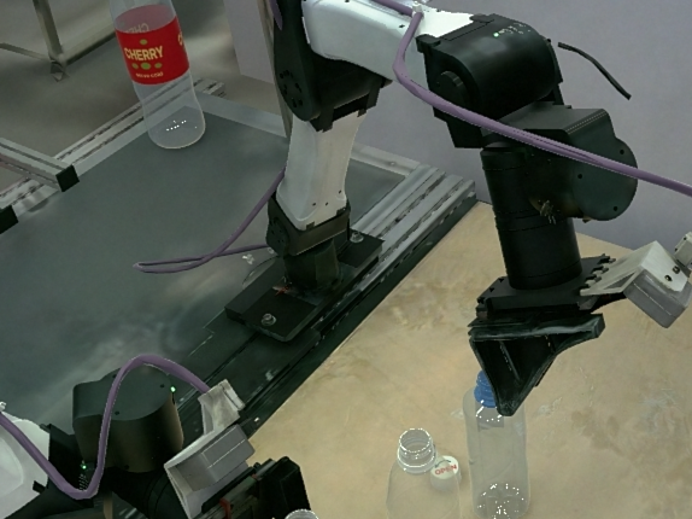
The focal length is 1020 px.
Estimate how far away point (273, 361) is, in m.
1.18
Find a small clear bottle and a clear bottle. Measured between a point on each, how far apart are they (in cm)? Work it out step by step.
Small clear bottle: at (496, 482), depth ≈ 93.5 cm
Clear bottle: at (411, 506), depth ≈ 80.6 cm
Difference in the image plane ≈ 7.1 cm
Depth difference = 93.5 - 80.6 = 12.9 cm
Total distance = √(difference in the image plane² + depth difference²) = √(7.1² + 12.9²) = 14.7 cm
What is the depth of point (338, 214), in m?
1.13
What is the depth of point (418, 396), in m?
1.12
